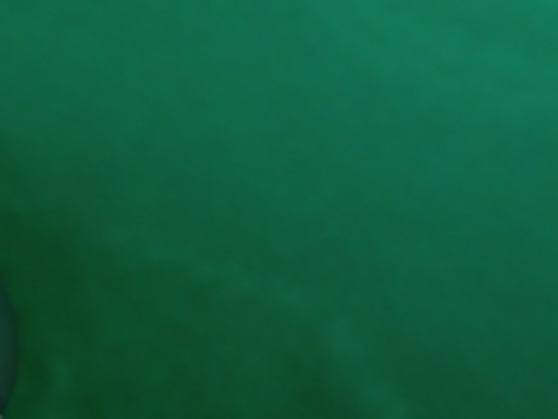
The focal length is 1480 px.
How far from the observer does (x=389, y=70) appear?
0.240ft

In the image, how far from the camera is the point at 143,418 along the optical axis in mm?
108

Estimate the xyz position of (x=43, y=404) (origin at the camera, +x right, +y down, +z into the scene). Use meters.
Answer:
(-0.018, 0.015, 0.117)

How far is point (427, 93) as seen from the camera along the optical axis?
7.3 cm

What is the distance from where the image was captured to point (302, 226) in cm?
8.5

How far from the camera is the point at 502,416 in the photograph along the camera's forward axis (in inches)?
3.42

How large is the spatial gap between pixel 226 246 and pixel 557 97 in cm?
2.6

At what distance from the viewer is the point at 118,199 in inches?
3.63

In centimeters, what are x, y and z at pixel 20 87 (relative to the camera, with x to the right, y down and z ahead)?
(-1.5, -0.7, 8.5)

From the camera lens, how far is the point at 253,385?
97 millimetres

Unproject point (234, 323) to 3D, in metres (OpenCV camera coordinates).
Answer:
(-0.003, 0.007, 0.095)

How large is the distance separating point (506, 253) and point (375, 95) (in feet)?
0.040

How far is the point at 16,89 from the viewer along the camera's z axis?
0.281 ft

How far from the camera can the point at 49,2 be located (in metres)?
0.077
